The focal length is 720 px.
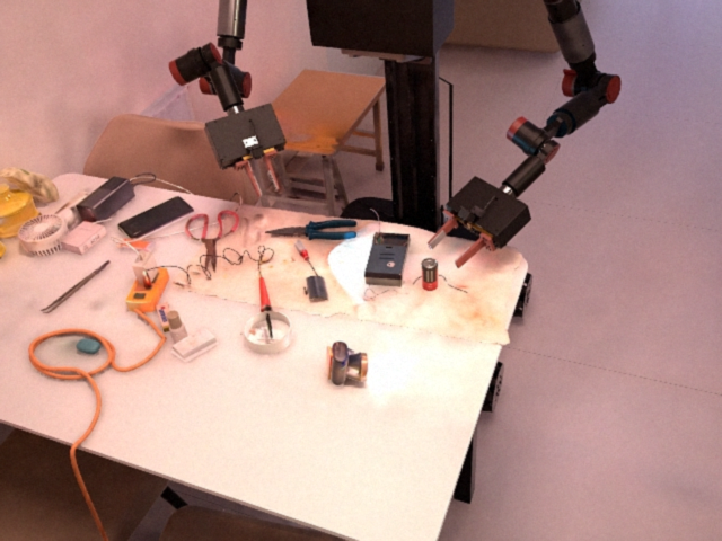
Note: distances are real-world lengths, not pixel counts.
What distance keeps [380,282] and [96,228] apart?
67.0 centimetres

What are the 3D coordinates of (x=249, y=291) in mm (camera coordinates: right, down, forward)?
(-222, 42, 1430)

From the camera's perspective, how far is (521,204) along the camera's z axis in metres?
1.351

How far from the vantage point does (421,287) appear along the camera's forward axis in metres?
1.399

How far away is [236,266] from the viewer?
1492 mm

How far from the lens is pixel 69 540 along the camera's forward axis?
4.613ft

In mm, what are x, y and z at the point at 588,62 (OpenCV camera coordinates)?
(482, -441, 1515)

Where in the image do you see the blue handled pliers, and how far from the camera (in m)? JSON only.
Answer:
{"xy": [293, 230], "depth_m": 1.542}

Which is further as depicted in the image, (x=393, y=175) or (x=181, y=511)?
(x=393, y=175)

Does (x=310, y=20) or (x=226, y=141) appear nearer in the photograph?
(x=226, y=141)

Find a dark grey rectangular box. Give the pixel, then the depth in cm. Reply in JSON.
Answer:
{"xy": [392, 251], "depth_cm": 143.6}

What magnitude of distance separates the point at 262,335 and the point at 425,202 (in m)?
0.982

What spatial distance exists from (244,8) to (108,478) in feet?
3.641

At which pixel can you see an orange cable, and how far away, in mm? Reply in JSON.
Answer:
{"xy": [42, 367], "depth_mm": 1302}

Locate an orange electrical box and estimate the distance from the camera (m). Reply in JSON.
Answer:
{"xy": [134, 299], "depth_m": 1.401}

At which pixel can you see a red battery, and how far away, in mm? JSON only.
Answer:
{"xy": [428, 267], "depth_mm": 1357}

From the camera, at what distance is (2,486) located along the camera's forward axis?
1.512 m

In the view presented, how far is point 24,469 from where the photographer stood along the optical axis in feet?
5.054

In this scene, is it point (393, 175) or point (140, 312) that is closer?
point (140, 312)

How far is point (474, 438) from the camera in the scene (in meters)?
1.721

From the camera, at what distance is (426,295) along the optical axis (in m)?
1.381

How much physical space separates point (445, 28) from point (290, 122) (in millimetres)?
1106
